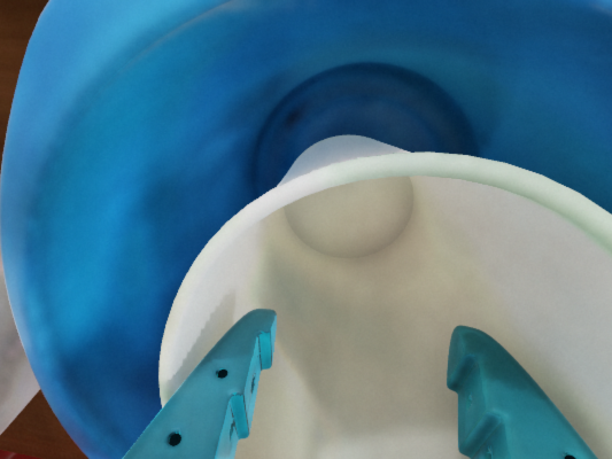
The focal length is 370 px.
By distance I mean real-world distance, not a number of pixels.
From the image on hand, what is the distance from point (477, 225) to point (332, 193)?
6.0cm

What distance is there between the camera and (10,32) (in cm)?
16.4

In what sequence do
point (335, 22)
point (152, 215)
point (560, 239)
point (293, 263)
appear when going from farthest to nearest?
point (293, 263), point (152, 215), point (335, 22), point (560, 239)

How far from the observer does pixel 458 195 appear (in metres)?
0.075

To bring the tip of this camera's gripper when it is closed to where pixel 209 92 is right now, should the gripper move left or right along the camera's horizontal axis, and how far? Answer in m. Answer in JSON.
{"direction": "left", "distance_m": 0.031}

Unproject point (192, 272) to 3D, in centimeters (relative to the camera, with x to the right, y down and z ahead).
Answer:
(-1.3, 0.5, 4.3)

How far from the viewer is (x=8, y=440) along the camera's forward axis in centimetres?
30.5

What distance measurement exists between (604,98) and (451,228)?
0.143 feet

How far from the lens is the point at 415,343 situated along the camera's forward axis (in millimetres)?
96

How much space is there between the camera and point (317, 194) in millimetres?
129

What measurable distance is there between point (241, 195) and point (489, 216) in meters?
0.106

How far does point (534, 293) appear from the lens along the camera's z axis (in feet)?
0.203

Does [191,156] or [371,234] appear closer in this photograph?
[191,156]

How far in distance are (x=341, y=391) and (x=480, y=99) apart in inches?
3.60

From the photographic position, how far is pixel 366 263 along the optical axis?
13.5cm

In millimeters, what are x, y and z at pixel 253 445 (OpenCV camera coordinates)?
(-11, 44, 75)

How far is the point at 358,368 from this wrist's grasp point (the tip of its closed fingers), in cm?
3.5

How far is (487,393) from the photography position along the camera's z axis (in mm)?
54

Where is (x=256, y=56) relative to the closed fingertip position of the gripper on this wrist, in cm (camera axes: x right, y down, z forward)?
(-2.0, -5.1, 0.3)

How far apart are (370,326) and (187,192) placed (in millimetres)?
67

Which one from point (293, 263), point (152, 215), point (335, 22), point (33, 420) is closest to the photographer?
point (335, 22)

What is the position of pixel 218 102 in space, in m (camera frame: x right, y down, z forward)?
(-0.021, -0.031, 0.089)

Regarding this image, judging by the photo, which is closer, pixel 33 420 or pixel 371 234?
pixel 371 234

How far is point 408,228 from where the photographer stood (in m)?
0.129

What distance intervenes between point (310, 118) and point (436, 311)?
96mm

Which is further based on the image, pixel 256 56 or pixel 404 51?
pixel 404 51

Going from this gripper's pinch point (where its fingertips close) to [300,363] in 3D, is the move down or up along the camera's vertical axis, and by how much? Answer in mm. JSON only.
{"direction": "down", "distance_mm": 19}
